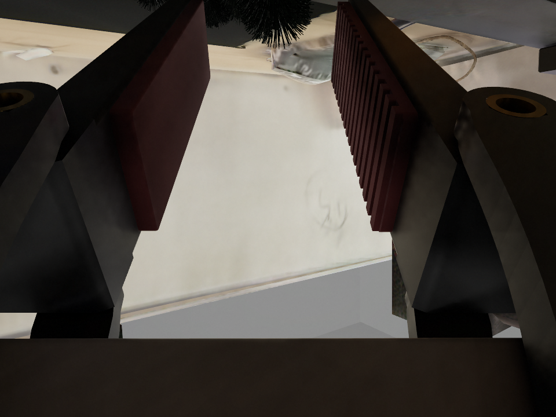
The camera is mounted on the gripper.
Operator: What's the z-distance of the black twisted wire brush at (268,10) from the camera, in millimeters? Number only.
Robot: 115
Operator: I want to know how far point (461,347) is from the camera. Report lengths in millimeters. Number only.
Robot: 26
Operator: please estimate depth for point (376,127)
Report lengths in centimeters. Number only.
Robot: 6.7
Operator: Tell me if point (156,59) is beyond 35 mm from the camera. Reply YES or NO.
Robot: YES
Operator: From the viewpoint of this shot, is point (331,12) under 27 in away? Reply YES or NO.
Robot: YES
